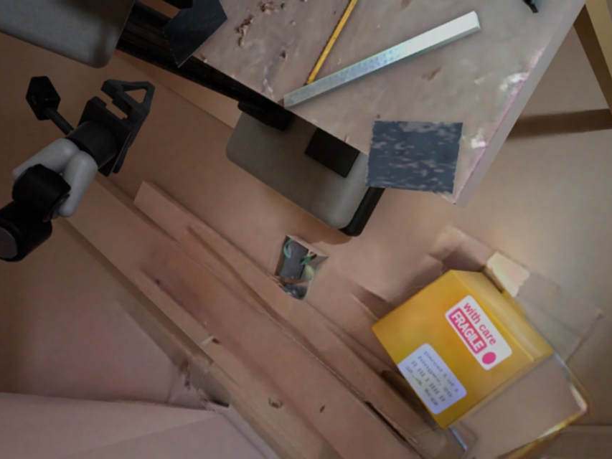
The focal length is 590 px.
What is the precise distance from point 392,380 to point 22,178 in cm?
111.7

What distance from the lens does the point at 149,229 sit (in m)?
2.060

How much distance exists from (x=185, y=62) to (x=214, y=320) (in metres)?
0.868

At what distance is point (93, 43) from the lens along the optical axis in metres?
0.974

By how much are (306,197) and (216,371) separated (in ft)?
2.292

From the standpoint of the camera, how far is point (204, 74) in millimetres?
1340

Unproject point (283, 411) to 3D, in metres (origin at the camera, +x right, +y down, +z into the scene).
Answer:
(-0.063, 0.520, 1.689)

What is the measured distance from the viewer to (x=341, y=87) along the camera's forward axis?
0.852 m

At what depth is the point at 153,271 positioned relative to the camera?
2.030 m

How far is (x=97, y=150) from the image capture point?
2.466ft

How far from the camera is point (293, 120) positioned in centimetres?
161.4

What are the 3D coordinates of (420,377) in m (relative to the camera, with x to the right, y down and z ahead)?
(0.260, 0.337, 1.339)

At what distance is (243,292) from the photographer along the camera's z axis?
185.6cm

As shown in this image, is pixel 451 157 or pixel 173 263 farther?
pixel 173 263

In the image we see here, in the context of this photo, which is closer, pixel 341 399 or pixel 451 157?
pixel 451 157

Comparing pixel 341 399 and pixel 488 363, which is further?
pixel 341 399

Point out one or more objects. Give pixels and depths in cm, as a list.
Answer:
- metal ruler [397, 56]: 79.8 cm
- yellow parcel box [438, 331]: 131.9 cm
- wooden board [343, 360]: 164.1 cm
- yellow pencil [353, 2]: 85.1 cm

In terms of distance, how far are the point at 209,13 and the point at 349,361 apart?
1.001 metres
